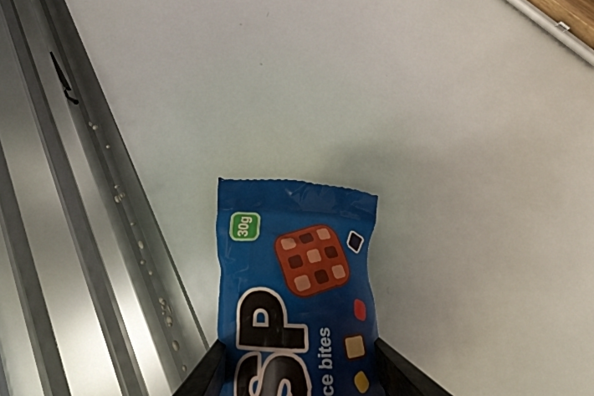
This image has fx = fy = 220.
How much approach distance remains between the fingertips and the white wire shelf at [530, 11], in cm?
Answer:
13.6
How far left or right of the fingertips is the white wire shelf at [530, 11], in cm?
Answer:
right by 19.0
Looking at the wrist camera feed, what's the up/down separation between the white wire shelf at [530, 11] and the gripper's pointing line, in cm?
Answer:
up by 16.8
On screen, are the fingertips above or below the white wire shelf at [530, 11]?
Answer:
below
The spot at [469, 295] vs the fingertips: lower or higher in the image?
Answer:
higher
